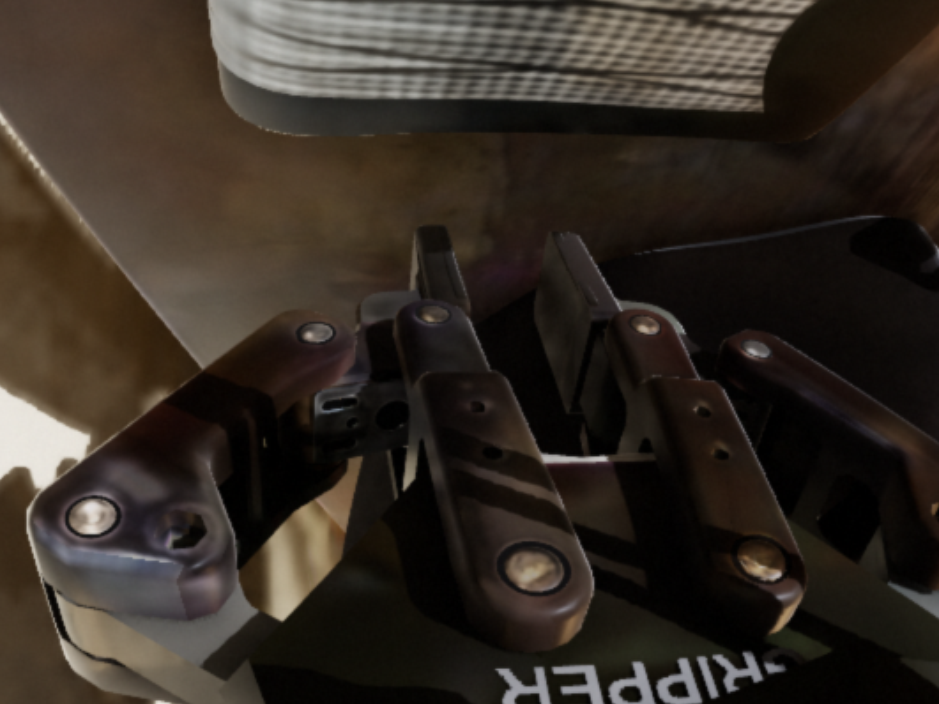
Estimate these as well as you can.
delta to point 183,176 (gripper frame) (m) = 0.069 left, 0.015 up, 0.020 forward
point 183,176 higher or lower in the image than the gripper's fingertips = higher
